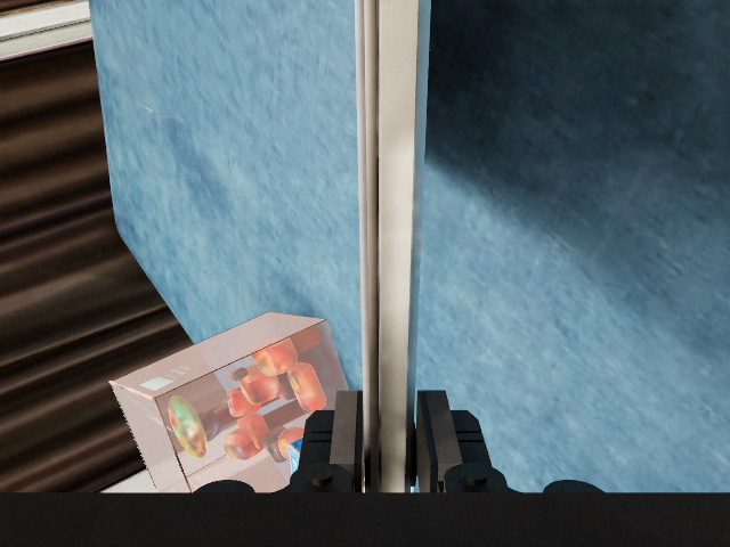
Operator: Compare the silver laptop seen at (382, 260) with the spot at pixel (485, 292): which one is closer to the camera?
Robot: The silver laptop seen at (382, 260)
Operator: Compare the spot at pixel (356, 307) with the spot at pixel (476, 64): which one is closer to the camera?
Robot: The spot at pixel (476, 64)
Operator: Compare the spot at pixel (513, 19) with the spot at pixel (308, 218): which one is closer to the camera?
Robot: The spot at pixel (513, 19)
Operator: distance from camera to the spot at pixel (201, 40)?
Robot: About 492mm
